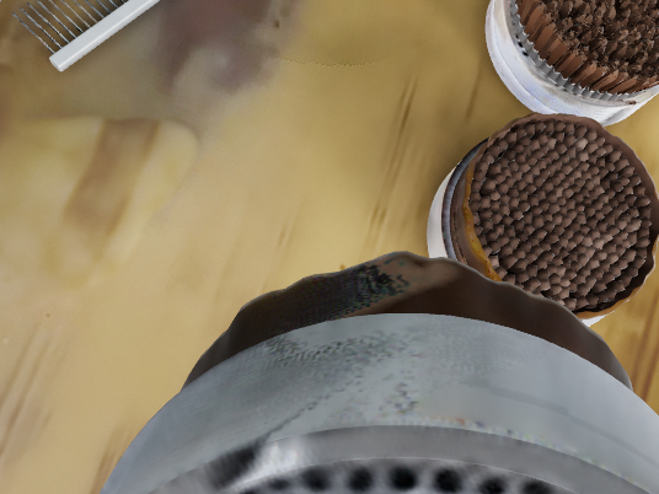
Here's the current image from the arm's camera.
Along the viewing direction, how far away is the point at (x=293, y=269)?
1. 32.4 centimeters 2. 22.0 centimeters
1
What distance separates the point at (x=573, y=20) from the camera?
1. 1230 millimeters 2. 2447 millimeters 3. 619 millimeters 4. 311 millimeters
4
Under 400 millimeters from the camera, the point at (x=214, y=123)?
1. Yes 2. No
1
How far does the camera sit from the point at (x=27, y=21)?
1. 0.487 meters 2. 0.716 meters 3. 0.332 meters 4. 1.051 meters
3
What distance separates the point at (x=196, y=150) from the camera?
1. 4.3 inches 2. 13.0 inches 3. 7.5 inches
2
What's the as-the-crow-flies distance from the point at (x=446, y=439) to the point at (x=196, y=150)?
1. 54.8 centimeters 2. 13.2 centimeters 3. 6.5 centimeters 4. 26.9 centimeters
4
